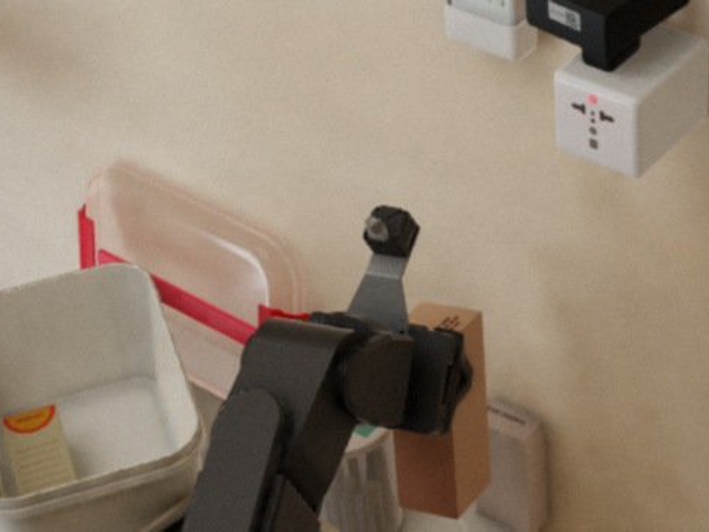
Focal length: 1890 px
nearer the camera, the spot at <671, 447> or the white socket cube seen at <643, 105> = white socket cube seen at <643, 105>
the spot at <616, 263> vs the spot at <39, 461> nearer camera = spot at <616, 263>
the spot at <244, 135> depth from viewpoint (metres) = 1.47
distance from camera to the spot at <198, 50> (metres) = 1.44
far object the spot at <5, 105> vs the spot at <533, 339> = spot at <5, 105>
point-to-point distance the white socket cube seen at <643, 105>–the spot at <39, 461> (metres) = 0.67
